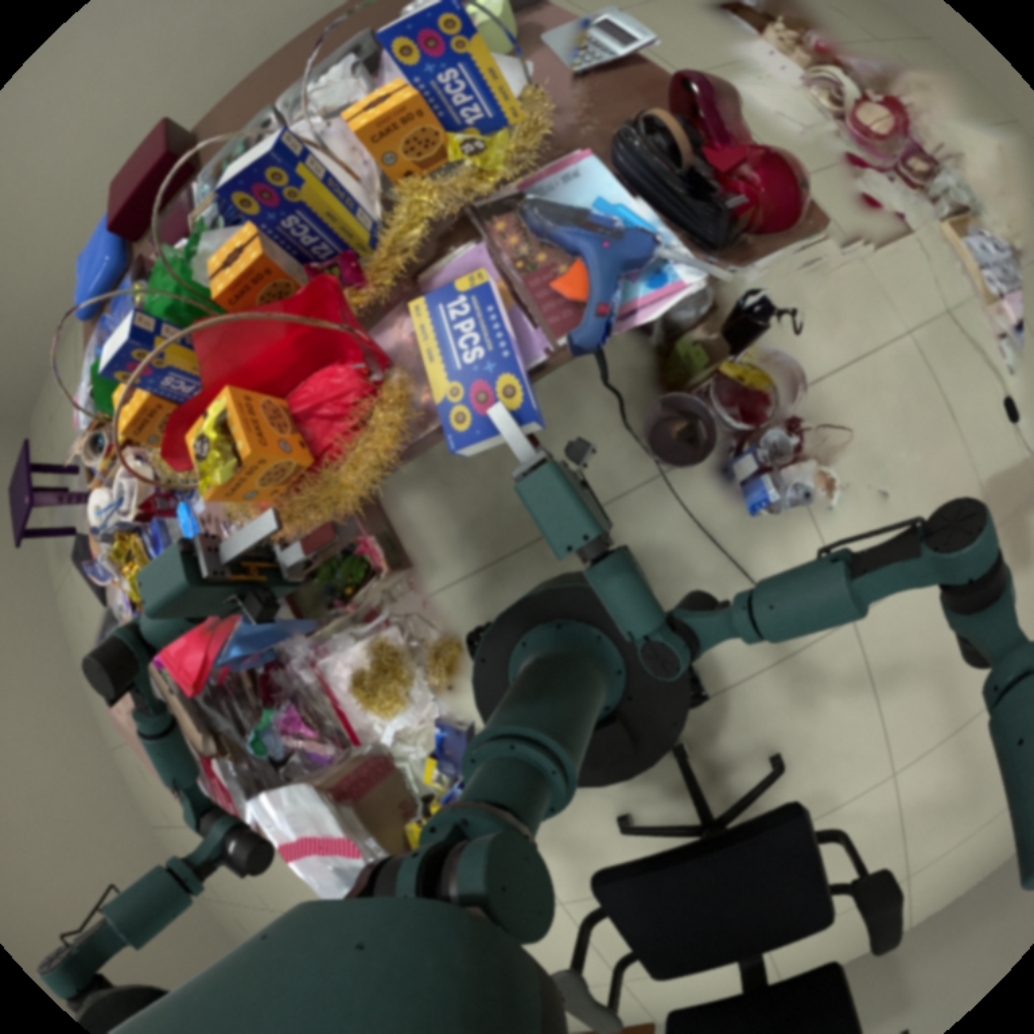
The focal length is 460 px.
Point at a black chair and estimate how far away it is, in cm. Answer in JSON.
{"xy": [679, 894], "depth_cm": 68.8}
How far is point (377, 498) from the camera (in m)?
1.342
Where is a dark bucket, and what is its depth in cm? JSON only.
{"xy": [676, 438], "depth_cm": 112.1}
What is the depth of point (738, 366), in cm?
90.8
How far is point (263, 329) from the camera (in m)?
0.431
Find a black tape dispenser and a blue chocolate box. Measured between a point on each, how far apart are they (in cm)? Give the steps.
Black tape dispenser: pixel (637, 159), depth ≈ 39.6 cm
Blue chocolate box: pixel (470, 373), depth ≈ 44.9 cm
Gap across the image ≈ 31.3 cm
Depth gap = 44.9 - 39.6 = 5.3 cm
Straight-line distance = √(gap across the image² + depth gap²) = √(31.3² + 5.3²) = 31.7 cm
